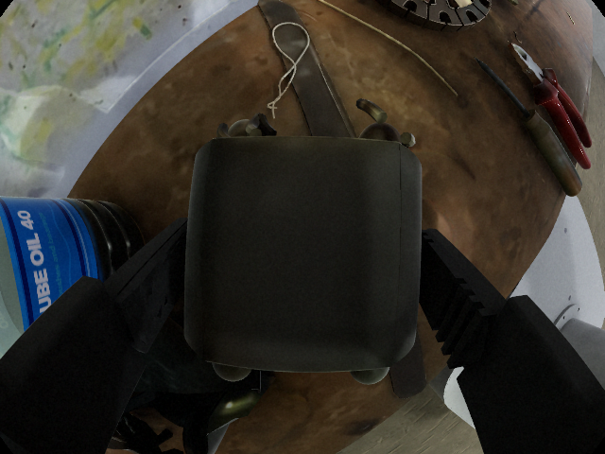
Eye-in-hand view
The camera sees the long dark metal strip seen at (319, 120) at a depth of 150 millimeters.
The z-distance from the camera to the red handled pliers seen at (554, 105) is 139 millimeters.
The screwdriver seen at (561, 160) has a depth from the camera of 136 millimeters.
